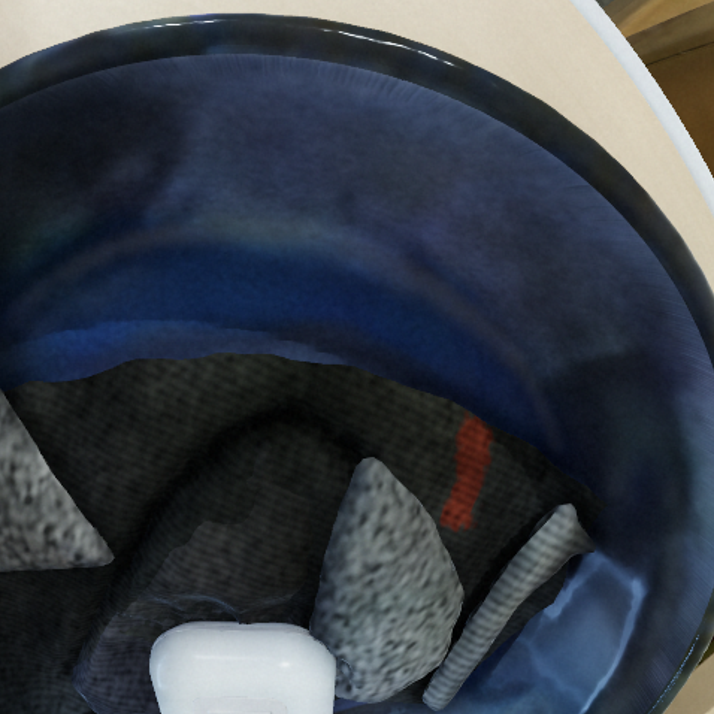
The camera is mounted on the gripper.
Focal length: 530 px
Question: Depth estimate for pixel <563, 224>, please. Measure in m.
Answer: about 0.071 m

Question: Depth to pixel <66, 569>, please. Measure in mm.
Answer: about 98 mm

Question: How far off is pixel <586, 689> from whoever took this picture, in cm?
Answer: about 10.1 cm

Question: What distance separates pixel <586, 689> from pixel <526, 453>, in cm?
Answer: about 6.1 cm

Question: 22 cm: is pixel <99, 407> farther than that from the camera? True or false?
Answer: false

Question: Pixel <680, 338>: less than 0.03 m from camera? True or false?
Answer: false

